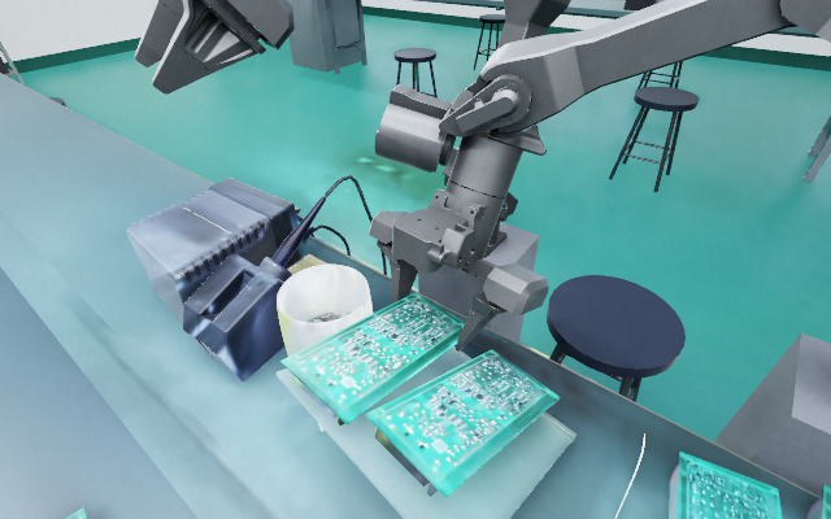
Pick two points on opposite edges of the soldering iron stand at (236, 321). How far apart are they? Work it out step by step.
Real span ≈ 13.1 cm
Edge pixels: (206, 354), (286, 268)
Span in the image = √((286 - 206)² + (354 - 268)²) = 117 px
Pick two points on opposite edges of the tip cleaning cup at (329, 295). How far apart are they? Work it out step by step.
Real span ≈ 10.0 cm
Edge pixels: (279, 321), (364, 278)
Span in the image = √((364 - 279)² + (321 - 278)²) = 95 px
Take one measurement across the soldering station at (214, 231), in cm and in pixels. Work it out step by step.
Real span ≈ 18.4 cm
Edge pixels: (148, 280), (266, 193)
Span in the image = √((266 - 148)² + (280 - 193)²) = 147 px
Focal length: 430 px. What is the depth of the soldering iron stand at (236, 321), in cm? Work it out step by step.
Distance = focal length × real span / span in the image = 430 × 13.1 / 117 = 48.1 cm
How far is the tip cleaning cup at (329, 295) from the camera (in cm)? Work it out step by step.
Distance = focal length × real span / span in the image = 430 × 10.0 / 95 = 45.3 cm
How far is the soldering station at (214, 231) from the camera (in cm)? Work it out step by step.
Distance = focal length × real span / span in the image = 430 × 18.4 / 147 = 53.8 cm
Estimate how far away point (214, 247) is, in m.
0.494
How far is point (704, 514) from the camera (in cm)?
33.9
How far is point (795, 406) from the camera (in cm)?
43.9
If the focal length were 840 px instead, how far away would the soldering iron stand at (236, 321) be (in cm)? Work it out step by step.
Distance = focal length × real span / span in the image = 840 × 13.1 / 117 = 94.1 cm
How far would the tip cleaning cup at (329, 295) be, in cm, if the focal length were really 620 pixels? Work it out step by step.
Distance = focal length × real span / span in the image = 620 × 10.0 / 95 = 65.3 cm
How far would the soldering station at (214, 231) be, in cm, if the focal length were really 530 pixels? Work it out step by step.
Distance = focal length × real span / span in the image = 530 × 18.4 / 147 = 66.3 cm
